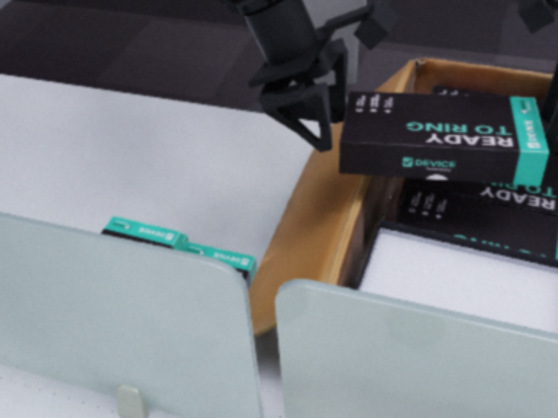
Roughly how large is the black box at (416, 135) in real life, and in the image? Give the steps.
Physical size: about 19.7 cm
Edges: (340, 132), (546, 142)
Size in the image = sqrt((546 - 340)^2 + (142 - 132)^2) = 206 px
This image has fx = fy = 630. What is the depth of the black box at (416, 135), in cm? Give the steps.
Depth = focal length * physical size / size in the image = 630 * 19.7 / 206 = 60.2 cm
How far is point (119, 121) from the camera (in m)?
1.155
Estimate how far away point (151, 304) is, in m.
0.571
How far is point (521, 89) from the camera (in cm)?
84.9
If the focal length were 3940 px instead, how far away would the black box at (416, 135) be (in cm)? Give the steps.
Depth = focal length * physical size / size in the image = 3940 * 19.7 / 206 = 376.8 cm
